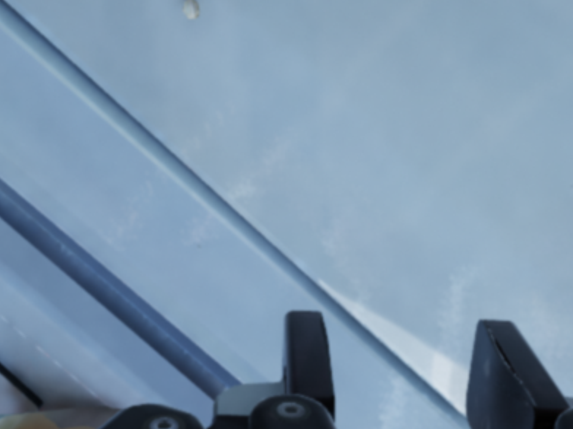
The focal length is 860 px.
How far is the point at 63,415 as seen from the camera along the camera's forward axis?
51.1 cm

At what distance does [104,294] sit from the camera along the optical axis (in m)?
0.50

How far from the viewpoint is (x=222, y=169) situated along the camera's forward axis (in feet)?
1.16

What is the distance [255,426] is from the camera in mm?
121

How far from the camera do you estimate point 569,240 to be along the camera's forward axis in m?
0.30

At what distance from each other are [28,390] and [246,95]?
0.976 feet

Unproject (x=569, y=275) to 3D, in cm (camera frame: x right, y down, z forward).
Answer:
(10.0, 2.2, 31.2)

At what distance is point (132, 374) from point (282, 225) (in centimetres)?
16.8

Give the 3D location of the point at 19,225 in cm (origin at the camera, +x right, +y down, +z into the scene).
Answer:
(-15.4, 0.6, 49.0)

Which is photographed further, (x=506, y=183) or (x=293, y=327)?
(x=506, y=183)

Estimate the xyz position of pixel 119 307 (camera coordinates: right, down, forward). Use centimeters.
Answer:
(-9.8, 5.5, 50.2)

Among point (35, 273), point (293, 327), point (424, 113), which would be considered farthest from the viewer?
point (35, 273)

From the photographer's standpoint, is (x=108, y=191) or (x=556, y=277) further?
(x=108, y=191)

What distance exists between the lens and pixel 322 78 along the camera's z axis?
11.92 inches

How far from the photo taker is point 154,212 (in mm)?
384

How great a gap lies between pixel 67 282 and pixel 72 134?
13.1 cm

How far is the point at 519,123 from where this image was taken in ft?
0.93

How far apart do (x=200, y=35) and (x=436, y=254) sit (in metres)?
0.12

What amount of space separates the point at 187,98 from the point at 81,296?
0.19m

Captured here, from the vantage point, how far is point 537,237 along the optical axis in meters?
0.31

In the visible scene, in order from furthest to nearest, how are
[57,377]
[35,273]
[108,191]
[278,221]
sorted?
[57,377] > [35,273] > [108,191] > [278,221]

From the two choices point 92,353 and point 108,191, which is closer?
point 108,191

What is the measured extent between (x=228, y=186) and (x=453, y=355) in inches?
4.65
